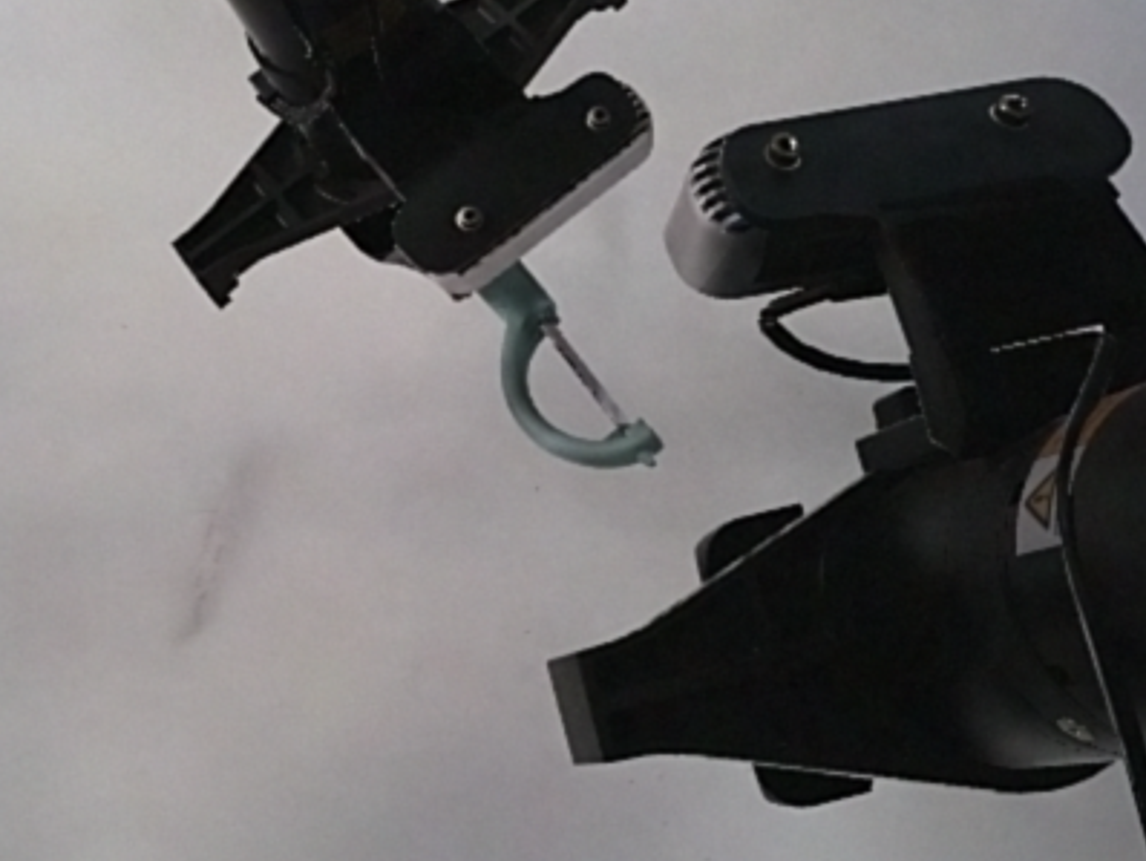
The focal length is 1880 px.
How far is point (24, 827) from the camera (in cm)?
55.5
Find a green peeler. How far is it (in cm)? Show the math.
Pixel: (528, 312)
Edge pixels: (515, 417), (584, 364)
Apparent size = √((584 - 515)² + (417 - 364)²) = 87 px
Physical size ≈ 2.8 cm
Depth = focal length × physical size / apparent size = 1880 × 2.8 / 87 = 60.5 cm
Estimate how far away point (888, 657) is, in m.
0.33
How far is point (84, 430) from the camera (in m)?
0.68
